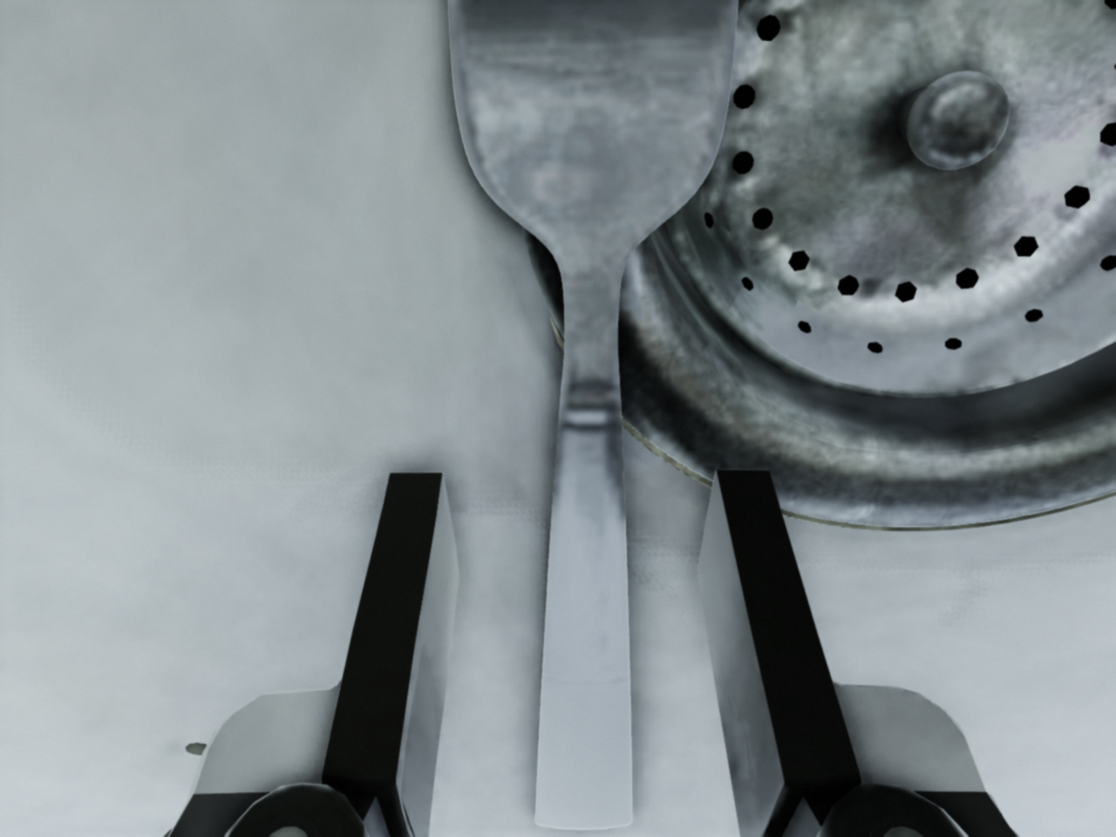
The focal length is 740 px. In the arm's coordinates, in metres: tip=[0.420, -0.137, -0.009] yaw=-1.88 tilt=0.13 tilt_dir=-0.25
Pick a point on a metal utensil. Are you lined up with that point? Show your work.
Metal utensil: at (575, 112)
Spot straight below the gripper: (579, 485)
Error right in the image ~ -0.002 m
Error up in the image ~ 0.051 m
Image right, in the arm's axes = (cos(yaw), sin(yaw)) = (cos(-1.88), sin(-1.88)) = (-0.304, -0.953)
Image up, in the arm's axes = (-sin(yaw), cos(yaw)) = (0.953, -0.304)
Move = error right * image right + error up * image up = -0.002 * (-0.304, -0.953) + 0.051 * (0.953, -0.304) = (0.049, -0.014) m
New position = tip + move = (0.420, -0.137) + (0.049, -0.014) = (0.469, -0.151) m
Length of the move = sqrt(0.049**2 + (-0.014)**2) = 0.051 m
Lined up (within 0.02 m)? 0.051 >= 0.02, so no
